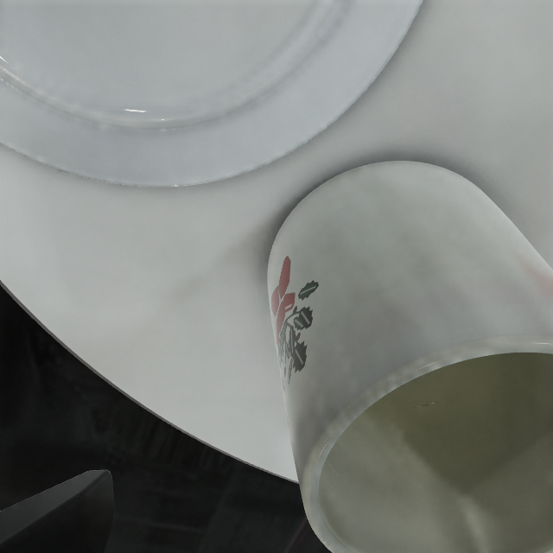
how far is pixel x=238, y=60 off the gripper centerline, left or right? [cm] Return JSON. Use signs: + is left.
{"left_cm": 2.4}
How far away along the pointing direction is pixel x=238, y=60 from the gripper fingertips? [cm] Return JSON.
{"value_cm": 7.4}
I'm teleoperating. How do I nudge the gripper in its own frame to get to pixel x=462, y=52? [cm] Return JSON. Count left and up and forward as positive.
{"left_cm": -5.0, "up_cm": 10.8, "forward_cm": 9.0}
